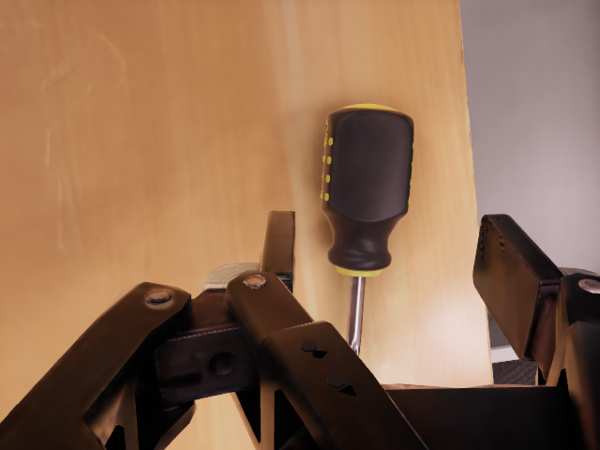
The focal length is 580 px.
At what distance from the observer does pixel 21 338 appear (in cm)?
23.8

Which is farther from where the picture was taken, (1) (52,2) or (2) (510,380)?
(2) (510,380)

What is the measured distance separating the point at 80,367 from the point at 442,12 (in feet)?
0.626

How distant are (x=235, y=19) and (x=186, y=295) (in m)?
0.144

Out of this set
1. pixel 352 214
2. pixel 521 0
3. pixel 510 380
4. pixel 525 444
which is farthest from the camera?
pixel 510 380

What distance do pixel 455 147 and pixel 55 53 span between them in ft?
0.520

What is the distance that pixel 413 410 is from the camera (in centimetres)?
8.7

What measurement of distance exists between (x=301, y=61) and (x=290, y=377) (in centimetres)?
16.4

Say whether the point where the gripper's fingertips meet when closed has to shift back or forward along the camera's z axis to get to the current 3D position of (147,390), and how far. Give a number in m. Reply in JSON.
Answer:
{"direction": "back", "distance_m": 0.054}

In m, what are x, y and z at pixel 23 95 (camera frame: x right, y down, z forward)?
(-0.106, -0.050, 0.224)

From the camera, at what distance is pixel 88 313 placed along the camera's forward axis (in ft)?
0.779

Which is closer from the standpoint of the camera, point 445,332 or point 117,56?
point 117,56

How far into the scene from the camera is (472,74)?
433 millimetres

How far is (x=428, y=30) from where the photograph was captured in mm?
225

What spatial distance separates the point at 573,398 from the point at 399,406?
2.5 cm

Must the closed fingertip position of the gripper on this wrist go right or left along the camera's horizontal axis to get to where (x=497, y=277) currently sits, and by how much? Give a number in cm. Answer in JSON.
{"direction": "right", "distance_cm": 2.6}

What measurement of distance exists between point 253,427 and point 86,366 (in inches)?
1.41

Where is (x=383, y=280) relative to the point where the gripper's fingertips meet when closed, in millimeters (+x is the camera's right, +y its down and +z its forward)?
(11, 18, 74)

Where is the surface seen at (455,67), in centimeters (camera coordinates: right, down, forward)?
(6.0, -6.1, 22.7)

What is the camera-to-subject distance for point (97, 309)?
237 mm

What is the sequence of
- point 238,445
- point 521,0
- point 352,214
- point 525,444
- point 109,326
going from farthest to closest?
point 521,0 > point 238,445 > point 352,214 > point 109,326 > point 525,444

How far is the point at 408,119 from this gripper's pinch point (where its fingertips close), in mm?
59

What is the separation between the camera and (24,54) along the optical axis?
0.221 meters

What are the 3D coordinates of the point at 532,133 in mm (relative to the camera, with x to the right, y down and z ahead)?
(175, -69, 442)

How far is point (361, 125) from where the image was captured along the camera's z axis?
7.93 inches

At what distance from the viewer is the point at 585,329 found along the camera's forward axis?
97 mm
